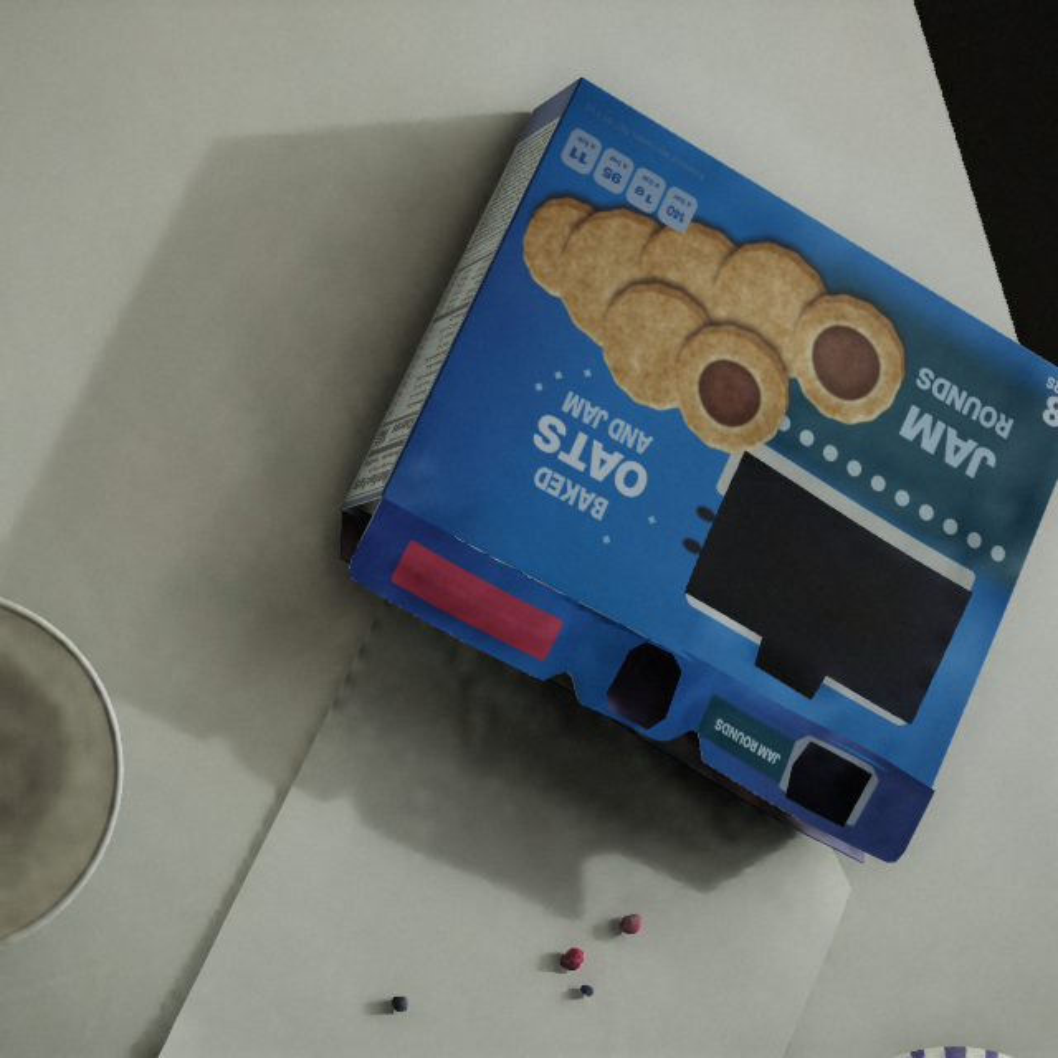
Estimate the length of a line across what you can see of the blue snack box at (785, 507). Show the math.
Real size: about 20.2 cm
Endpoints: (435, 310), (998, 628)
Size in pixels = sqrt((998 - 435)^2 + (628 - 310)^2) = 647 px
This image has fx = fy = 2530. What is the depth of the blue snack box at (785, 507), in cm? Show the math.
Depth = focal length * real size / size in pixels = 2530 * 20.2 / 647 = 79.0 cm
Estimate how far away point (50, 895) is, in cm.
61.2
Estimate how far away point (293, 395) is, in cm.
75.8
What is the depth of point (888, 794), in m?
0.773
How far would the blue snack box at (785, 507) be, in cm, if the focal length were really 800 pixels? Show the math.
Depth = focal length * real size / size in pixels = 800 * 20.2 / 647 = 25.0 cm
